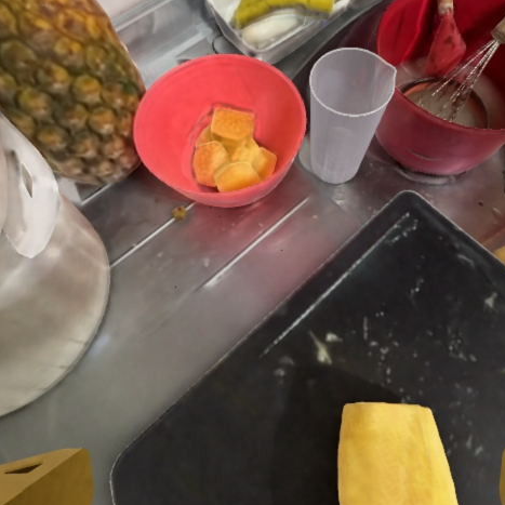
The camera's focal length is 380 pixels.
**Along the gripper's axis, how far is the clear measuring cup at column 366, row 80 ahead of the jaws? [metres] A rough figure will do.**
0.37

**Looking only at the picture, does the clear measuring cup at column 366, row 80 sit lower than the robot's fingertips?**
no

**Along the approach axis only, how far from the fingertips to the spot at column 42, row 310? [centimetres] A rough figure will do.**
15

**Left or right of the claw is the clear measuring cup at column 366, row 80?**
right

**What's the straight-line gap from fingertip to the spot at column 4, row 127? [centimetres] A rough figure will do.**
25

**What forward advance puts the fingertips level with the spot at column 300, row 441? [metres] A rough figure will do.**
0.16

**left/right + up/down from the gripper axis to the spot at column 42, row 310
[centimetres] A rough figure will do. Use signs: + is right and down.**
-16, 3

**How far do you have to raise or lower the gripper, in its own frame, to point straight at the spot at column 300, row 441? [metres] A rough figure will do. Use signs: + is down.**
0.13

